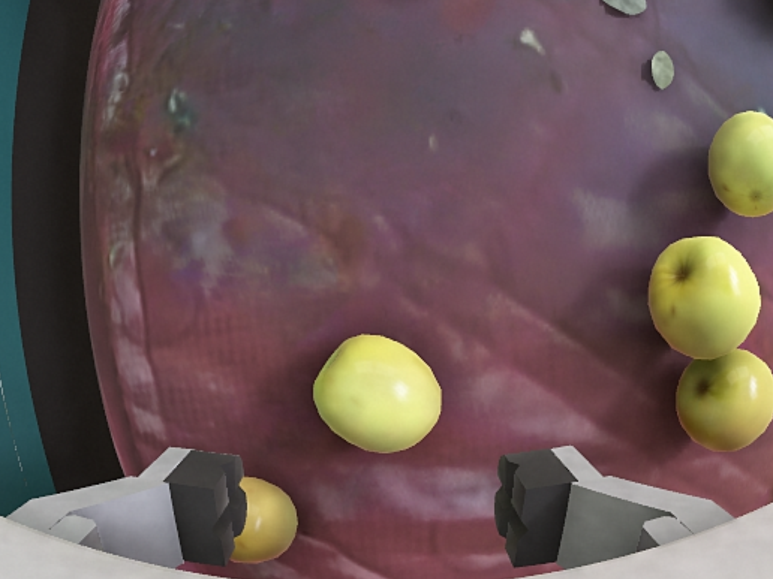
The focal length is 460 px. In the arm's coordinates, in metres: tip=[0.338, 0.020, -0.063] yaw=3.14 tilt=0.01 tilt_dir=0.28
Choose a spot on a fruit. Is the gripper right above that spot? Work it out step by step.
Fruit: at (367, 373)
Spot straight below the gripper: (371, 440)
Offset right in the picture ≈ -0.001 m
Offset up in the picture ≈ 0.018 m
Picture right, in the arm's axes = (cos(yaw), sin(yaw)) = (cos(3.14), sin(3.14)) = (-1.000, 0.002)
Picture up, in the arm's axes = (-sin(yaw), cos(yaw)) = (-0.002, -1.000)
Move = offset right · picture right + offset up · picture up = -0.001 · (-1.000, 0.002) + 0.018 · (-0.002, -1.000) = (0.001, -0.018) m
Goal = tip + move = (0.338, 0.020) + (0.001, -0.018) = (0.339, 0.002) m
Length of the move = √(0.001² + (-0.018)²) = 0.018 m
Lined up (within 0.02 m)? 0.018 < 0.02, so yes
